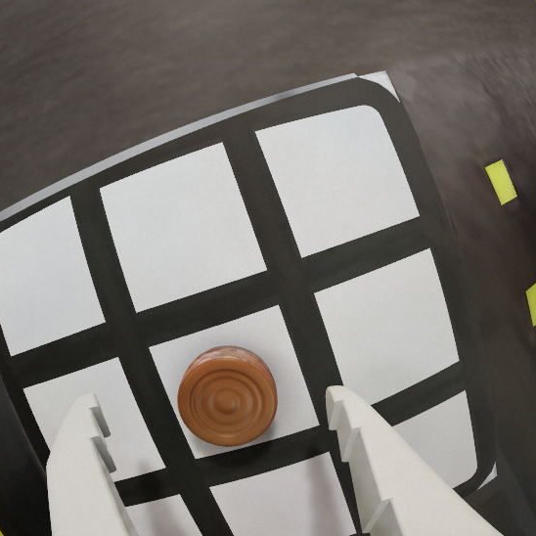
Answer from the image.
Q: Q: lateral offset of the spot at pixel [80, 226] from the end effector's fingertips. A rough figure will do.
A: The lateral move that lines the hand up with the spot at pixel [80, 226] is 3 inches left.
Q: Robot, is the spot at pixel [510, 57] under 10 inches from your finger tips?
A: yes
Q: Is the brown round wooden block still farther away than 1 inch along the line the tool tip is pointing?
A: no
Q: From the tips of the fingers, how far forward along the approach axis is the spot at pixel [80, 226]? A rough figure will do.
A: For the fingertips to be even with the spot at pixel [80, 226], the arm must advance 2 inches.
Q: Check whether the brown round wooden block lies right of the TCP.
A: no
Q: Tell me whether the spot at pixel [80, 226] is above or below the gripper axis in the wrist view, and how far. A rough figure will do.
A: Relative to where the jaws point in the wrist view, the spot at pixel [80, 226] is 1 inch up.
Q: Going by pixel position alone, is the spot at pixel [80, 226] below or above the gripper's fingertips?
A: The spot at pixel [80, 226] appears above the gripper's fingertips in the picture.
